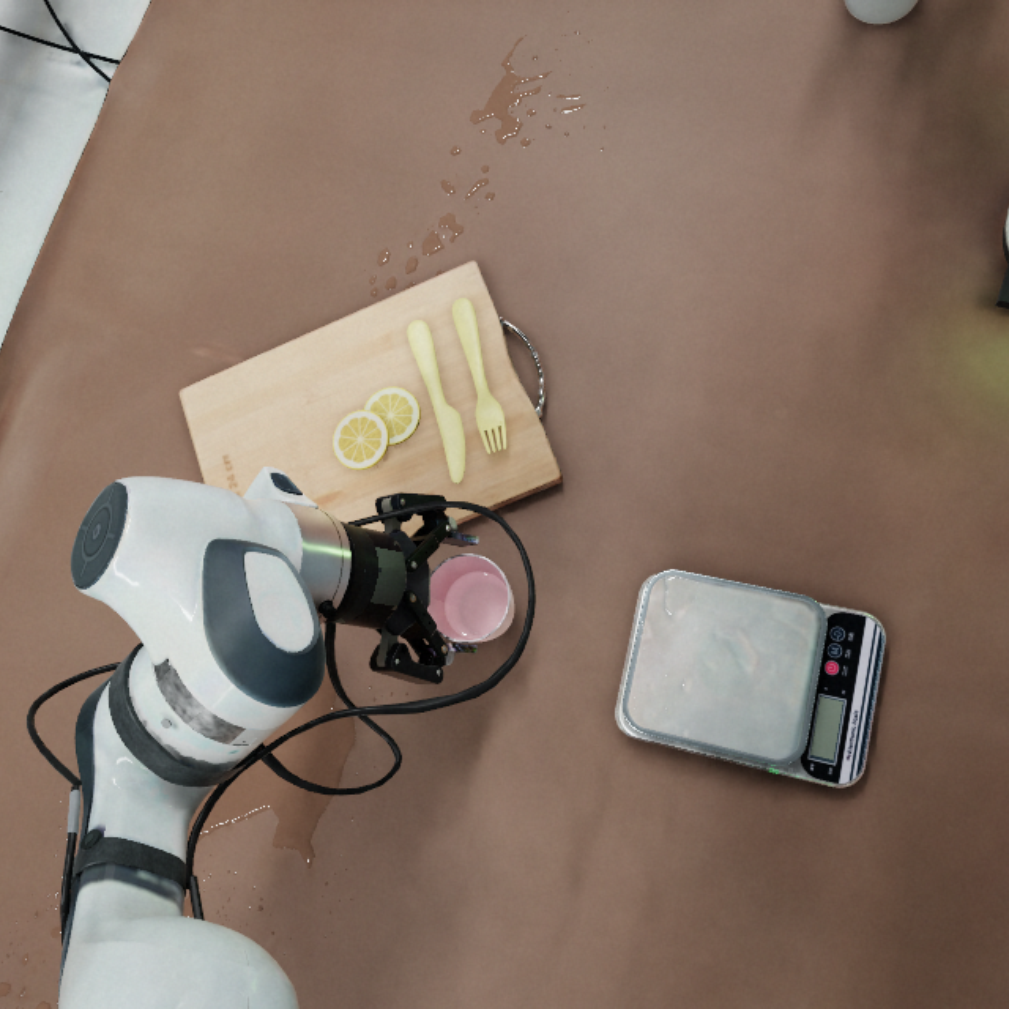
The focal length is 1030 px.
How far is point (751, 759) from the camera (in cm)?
83.7
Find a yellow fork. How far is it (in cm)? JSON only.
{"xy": [487, 412], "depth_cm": 97.2}
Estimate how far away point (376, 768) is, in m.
0.94
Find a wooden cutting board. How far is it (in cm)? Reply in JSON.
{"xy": [289, 410], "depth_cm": 102.4}
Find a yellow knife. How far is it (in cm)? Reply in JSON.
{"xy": [454, 461], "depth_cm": 96.8}
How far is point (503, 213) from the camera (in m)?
1.04
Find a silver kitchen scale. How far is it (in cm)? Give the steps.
Position in the image: (755, 669)
Edges: (627, 651), (876, 702)
Span in the image = √((876 - 627)² + (702 - 651)²) = 254 px
Actual span ≈ 20.3 cm
Depth = focal length · actual span / span in the image = 1030 · 20.3 / 254 = 82.3 cm
